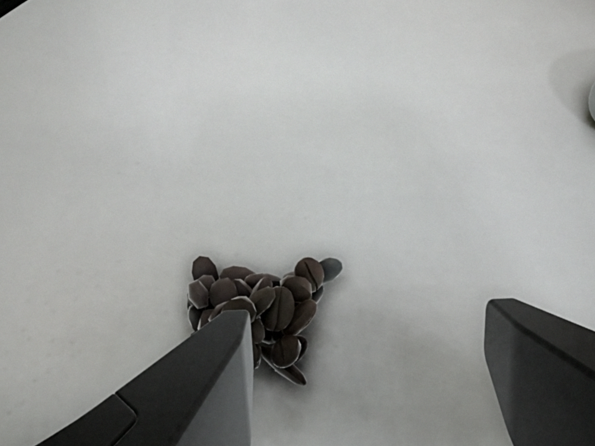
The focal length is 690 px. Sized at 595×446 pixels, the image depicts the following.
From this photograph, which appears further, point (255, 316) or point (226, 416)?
point (255, 316)

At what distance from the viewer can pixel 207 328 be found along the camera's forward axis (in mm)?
99

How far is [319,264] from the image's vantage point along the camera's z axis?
16.0 centimetres

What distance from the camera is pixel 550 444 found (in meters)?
0.088

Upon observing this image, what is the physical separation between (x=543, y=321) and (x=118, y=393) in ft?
0.188

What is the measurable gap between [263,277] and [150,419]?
0.308 ft

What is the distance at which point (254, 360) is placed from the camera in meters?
0.144

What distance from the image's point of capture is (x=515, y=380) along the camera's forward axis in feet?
0.317

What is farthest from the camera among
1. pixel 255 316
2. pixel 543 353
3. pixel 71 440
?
pixel 255 316

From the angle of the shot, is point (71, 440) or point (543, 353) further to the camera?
point (543, 353)

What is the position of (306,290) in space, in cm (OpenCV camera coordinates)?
(0.2, 1.5, 15.4)

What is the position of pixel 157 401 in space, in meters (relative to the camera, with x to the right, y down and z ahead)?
(-0.015, 0.019, 0.074)

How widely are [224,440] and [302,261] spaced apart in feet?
0.251

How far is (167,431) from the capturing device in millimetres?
67

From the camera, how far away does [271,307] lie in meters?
0.151

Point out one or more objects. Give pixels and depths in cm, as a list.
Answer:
- clump beans (276, 298): 15.0 cm

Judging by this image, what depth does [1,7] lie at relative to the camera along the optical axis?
423 millimetres
